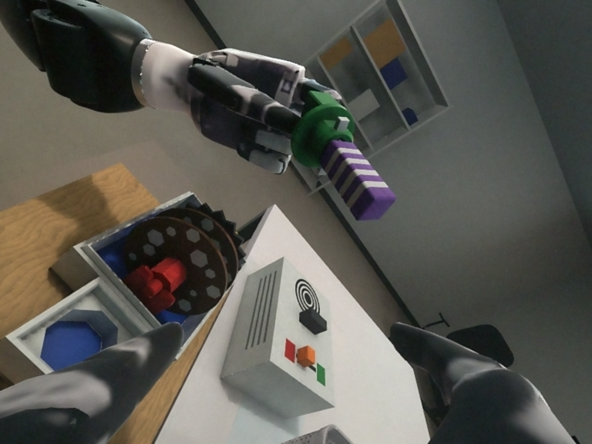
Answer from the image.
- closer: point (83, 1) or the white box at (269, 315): Point (83, 1)
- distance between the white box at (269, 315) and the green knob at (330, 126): 275 millimetres
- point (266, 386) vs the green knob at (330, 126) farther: Point (266, 386)
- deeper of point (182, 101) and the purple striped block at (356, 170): Point (182, 101)
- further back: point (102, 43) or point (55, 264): Point (55, 264)
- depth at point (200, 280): 275 millimetres
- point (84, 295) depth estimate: 231 millimetres
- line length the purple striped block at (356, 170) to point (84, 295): 244 millimetres
